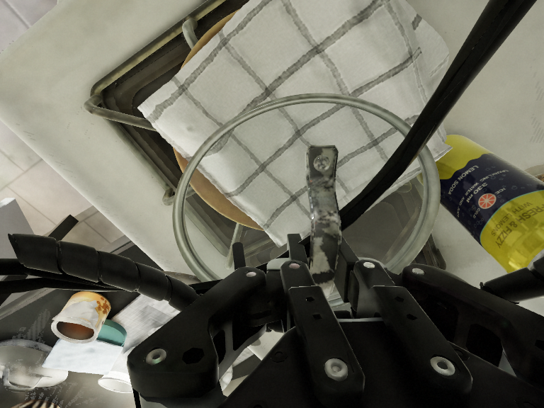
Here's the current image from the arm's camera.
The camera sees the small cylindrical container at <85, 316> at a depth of 0.559 m.
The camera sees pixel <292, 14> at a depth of 0.164 m.
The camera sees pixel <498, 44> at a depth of 0.077 m.
